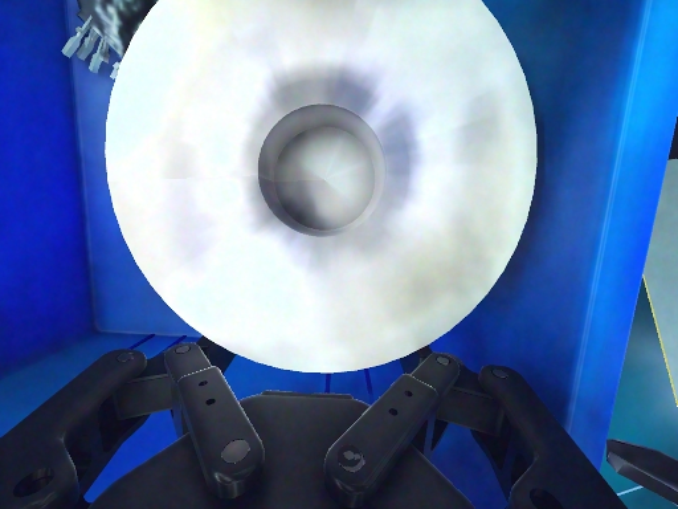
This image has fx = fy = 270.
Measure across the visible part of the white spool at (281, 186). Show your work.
Physical size ≈ 16.3 cm
Opposite edges: (108, 186), (533, 186)
Size in the image = 533 - 108 = 425 px
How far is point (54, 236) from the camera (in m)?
0.219
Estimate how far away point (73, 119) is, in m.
0.230
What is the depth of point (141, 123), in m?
0.101
